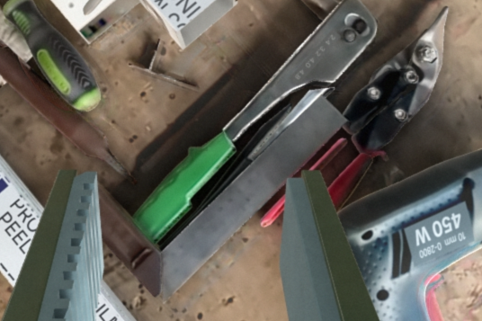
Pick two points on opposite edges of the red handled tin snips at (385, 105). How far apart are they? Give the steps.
Real size ≈ 4.5 cm
Edges: (361, 89), (408, 120)
Size in the image = √((408 − 361)² + (120 − 89)²) = 56 px
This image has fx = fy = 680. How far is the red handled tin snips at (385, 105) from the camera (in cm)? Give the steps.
Depth = focal length × real size / size in the image = 680 × 4.5 / 56 = 54.6 cm
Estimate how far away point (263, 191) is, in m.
0.531
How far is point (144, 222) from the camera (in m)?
0.535
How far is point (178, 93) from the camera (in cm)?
56.7
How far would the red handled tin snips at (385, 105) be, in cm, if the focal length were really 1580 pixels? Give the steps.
Depth = focal length × real size / size in the image = 1580 × 4.5 / 56 = 127.0 cm
